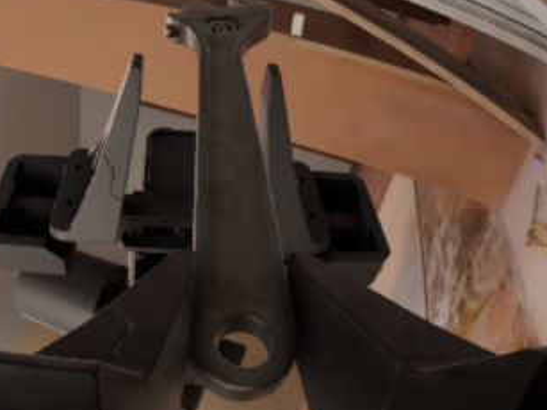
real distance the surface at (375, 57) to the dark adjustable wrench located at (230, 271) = 105 cm
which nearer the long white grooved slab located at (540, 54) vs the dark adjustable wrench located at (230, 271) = the dark adjustable wrench
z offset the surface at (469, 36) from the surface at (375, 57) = 69 cm
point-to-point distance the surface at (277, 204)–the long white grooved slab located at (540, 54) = 86 cm
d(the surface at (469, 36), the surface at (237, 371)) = 198 cm
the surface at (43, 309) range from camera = 27 cm
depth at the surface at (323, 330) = 8 cm
